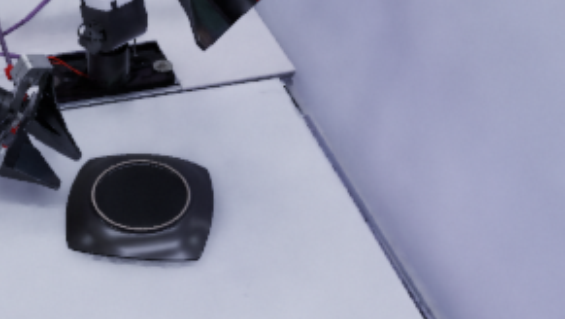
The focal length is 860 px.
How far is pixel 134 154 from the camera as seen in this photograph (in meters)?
1.174

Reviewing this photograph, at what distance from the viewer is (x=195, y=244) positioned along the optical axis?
1.072m

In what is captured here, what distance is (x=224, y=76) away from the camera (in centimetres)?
134.5

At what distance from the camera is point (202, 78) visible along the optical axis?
1.335 m

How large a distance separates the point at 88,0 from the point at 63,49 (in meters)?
0.185

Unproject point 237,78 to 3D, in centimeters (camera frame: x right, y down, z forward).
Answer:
(-7.1, -12.6, 134.6)

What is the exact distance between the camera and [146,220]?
107.1 cm

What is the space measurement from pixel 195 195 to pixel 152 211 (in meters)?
0.065

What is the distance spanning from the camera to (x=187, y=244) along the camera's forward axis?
106.7 cm

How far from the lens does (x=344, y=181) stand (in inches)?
48.30

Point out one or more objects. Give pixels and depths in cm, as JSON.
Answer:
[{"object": "dark square plate", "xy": [105, 205], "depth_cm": 108.2}]

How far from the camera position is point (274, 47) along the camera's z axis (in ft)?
4.658

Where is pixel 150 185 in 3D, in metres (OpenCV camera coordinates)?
(-0.174, 0.034, 1.118)
